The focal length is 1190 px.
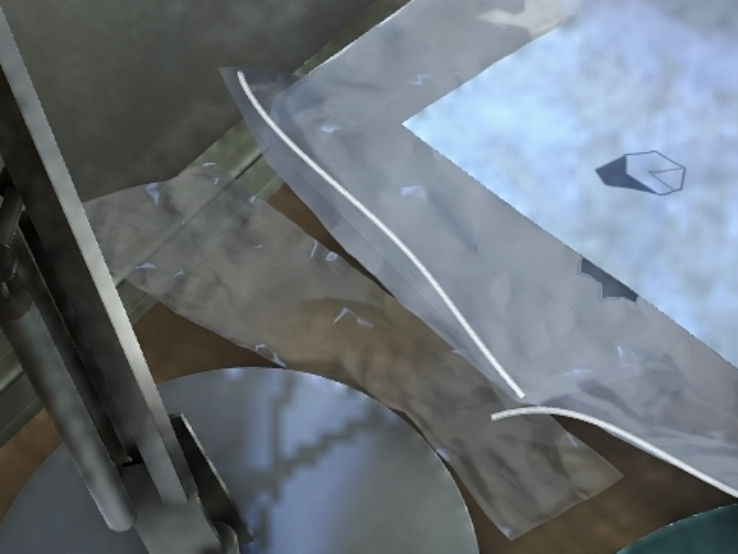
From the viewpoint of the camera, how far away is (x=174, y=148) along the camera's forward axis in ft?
2.536

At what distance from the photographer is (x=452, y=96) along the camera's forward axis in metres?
0.501

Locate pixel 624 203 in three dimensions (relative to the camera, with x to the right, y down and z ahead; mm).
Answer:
(104, -30, 482)

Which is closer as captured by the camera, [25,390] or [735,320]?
[735,320]

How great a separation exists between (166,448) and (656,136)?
0.896ft

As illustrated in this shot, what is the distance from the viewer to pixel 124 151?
734 mm

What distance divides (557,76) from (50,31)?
273 millimetres

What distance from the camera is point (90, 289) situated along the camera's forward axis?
11.14 inches

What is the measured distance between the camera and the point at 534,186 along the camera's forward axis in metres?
0.477

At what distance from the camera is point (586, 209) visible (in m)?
0.475

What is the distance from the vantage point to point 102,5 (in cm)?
65.4

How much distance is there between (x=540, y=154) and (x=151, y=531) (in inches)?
8.69

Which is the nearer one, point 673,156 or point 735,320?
point 735,320

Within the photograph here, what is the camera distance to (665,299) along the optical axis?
0.451m

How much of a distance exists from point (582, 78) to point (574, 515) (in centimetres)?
19.9

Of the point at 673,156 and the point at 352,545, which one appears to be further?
the point at 673,156

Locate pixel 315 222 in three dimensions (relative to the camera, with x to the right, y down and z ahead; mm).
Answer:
(-24, -24, 533)
